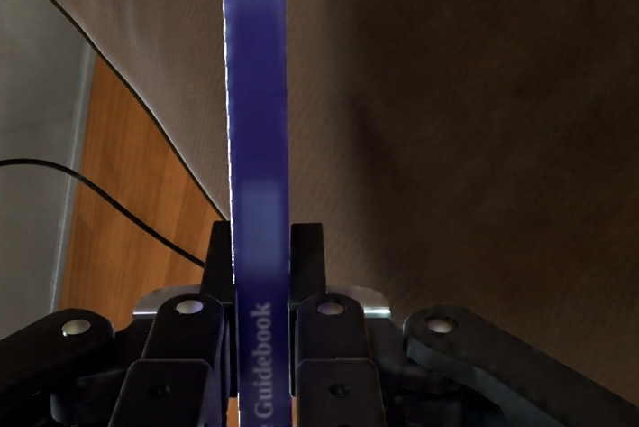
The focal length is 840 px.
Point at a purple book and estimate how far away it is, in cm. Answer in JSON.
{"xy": [266, 360], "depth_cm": 16.3}
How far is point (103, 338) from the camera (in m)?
0.137
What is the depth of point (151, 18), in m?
0.385
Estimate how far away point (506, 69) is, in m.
0.260
